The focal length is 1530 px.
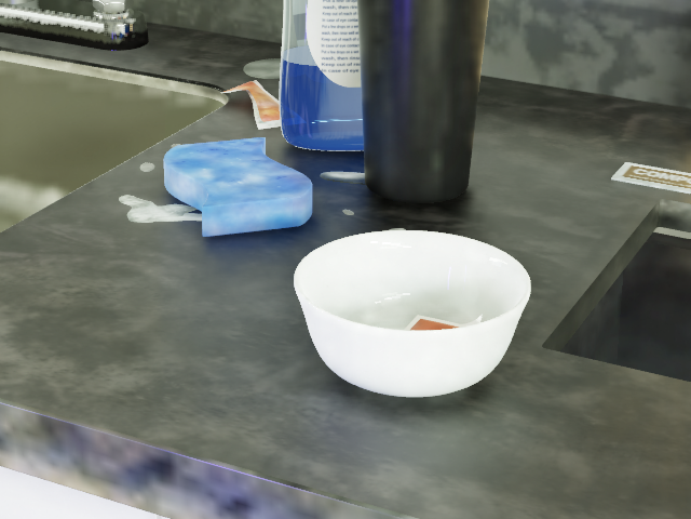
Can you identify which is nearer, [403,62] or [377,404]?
[377,404]

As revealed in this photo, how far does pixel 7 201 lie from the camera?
4.385 ft

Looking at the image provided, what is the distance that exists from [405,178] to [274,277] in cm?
13.7

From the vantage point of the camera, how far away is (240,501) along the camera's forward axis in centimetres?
70.7

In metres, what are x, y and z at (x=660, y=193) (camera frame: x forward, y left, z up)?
(1.014, -0.209, 0.044)

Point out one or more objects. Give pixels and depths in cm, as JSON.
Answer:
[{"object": "black cup", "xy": [414, 116], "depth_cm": 95.9}, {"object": "blue sponge", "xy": [231, 199], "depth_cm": 94.0}, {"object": "white bowl", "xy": [344, 282], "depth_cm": 81.1}]

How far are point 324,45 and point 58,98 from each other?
0.34 metres

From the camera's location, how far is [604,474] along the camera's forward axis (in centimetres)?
70.1

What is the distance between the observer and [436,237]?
818 millimetres

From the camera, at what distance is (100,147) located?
1.28 meters

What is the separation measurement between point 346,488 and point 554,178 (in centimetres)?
40.6

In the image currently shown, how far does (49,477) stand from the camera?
0.76 meters

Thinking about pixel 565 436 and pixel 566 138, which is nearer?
pixel 565 436

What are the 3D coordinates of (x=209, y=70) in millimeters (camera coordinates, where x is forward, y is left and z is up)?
(1240, 110, 153)

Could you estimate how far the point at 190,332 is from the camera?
823 millimetres

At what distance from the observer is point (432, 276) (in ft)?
2.69

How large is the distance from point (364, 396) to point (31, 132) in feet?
2.10

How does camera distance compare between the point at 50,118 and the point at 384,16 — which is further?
the point at 50,118
